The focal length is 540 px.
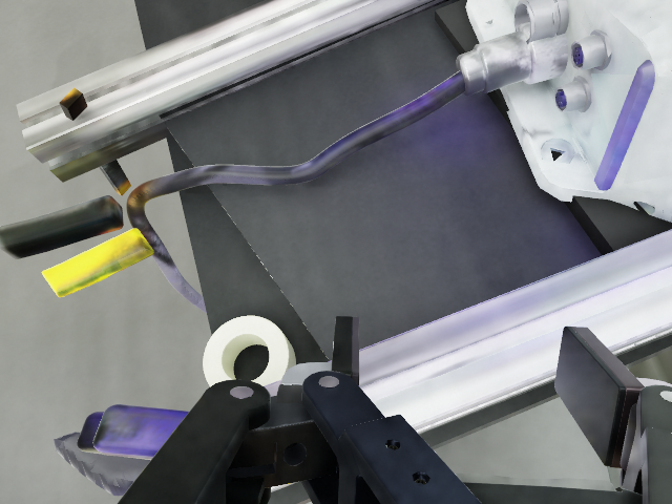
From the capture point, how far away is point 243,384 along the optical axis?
118mm

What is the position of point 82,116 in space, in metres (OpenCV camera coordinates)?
(-0.153, -0.082, 0.325)

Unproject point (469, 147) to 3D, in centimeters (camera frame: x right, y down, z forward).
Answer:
(7.7, -6.0, 31.1)

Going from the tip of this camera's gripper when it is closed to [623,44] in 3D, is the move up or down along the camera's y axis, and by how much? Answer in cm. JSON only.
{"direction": "up", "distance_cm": 11.6}

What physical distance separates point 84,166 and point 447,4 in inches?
10.32

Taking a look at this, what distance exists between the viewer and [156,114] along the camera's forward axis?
1.148 feet

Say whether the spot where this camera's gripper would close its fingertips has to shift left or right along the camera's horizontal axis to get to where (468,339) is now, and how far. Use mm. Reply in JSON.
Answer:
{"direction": "right", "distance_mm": 21}

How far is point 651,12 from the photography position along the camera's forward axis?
0.213m

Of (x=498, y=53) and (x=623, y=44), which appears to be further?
(x=498, y=53)

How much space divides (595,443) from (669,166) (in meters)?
0.160

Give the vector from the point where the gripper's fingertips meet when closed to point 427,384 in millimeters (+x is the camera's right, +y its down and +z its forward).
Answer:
(2, 28, 61)

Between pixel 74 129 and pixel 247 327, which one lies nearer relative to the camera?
pixel 247 327

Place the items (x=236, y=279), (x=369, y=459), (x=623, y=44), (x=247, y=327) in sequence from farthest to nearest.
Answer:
(x=236, y=279) → (x=247, y=327) → (x=623, y=44) → (x=369, y=459)

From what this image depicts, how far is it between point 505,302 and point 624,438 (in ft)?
0.377

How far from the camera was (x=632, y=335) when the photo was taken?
23.0 cm

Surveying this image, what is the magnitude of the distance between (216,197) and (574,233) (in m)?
0.202

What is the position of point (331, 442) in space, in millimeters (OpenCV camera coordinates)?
(-1, 37, 104)

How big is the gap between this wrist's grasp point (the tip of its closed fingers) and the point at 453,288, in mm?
111

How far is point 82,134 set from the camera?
328 mm

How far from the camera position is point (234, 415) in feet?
0.349

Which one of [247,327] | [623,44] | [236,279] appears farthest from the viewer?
[236,279]

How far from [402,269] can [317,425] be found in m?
0.180

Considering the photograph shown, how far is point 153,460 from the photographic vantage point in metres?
0.092

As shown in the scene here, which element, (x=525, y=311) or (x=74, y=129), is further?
(x=74, y=129)

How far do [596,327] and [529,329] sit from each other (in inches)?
1.08

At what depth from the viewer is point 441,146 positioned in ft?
1.030

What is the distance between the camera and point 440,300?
0.902 feet
